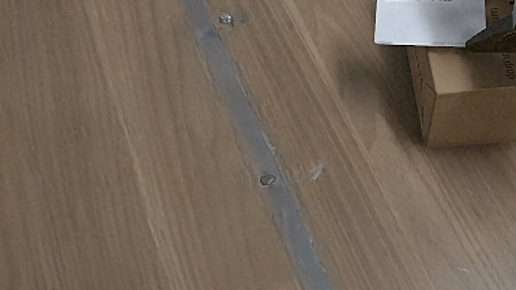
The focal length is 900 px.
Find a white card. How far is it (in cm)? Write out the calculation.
Position in the image: (425, 19)
Opposite edges: (375, 17), (485, 21)
Size in pixels = sqrt((485 - 375)^2 + (21 - 17)^2) = 110 px
Real size ≈ 8.6 cm
Depth = focal length * real size / size in pixels = 900 * 8.6 / 110 = 70.4 cm
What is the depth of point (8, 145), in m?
0.728
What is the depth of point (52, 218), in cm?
68.9
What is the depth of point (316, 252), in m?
0.680
